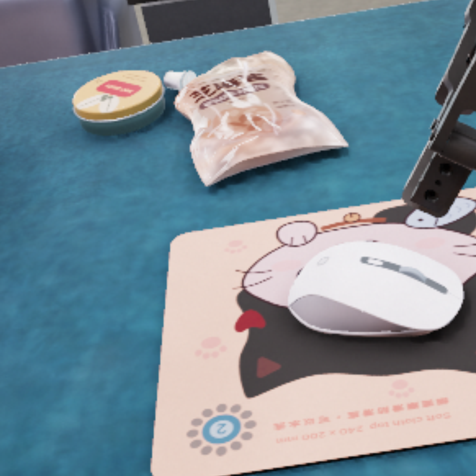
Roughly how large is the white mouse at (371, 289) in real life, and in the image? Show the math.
Actual size ≈ 9.7 cm
Opposite edges: (289, 289), (462, 289)
Size in pixels = 462 - 289 = 173 px
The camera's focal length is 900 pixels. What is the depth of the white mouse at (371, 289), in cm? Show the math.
Distance = focal length × actual size / size in pixels = 900 × 9.7 / 173 = 50.5 cm
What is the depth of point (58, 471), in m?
0.447
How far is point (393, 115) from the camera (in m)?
0.700
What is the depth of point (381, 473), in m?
0.418
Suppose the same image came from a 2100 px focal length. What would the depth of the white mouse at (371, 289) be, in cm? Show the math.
Distance = focal length × actual size / size in pixels = 2100 × 9.7 / 173 = 117.7 cm
